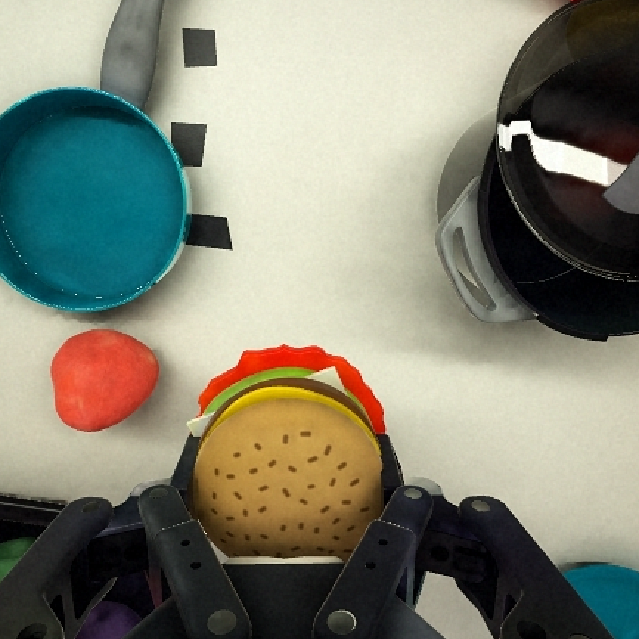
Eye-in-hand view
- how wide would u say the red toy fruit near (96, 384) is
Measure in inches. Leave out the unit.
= 2.0
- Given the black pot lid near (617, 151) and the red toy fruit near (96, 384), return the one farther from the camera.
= red toy fruit
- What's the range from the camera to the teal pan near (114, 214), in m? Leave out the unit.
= 0.301
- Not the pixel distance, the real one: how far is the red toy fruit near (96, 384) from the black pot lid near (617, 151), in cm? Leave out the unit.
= 24.6
